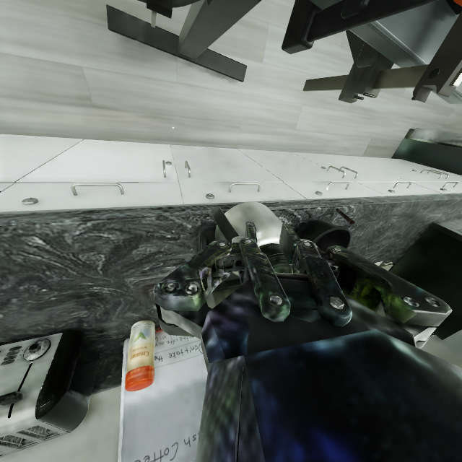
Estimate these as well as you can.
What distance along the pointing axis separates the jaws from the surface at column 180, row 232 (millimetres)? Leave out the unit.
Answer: 233
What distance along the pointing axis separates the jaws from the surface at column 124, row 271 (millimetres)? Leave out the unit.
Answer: 198
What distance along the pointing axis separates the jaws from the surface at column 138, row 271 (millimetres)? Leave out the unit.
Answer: 210
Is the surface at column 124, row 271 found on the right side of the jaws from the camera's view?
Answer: No.
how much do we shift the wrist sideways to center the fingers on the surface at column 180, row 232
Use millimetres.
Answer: 168 left
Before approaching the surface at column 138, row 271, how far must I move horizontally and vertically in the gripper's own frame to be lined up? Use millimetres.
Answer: 288 left and 224 down
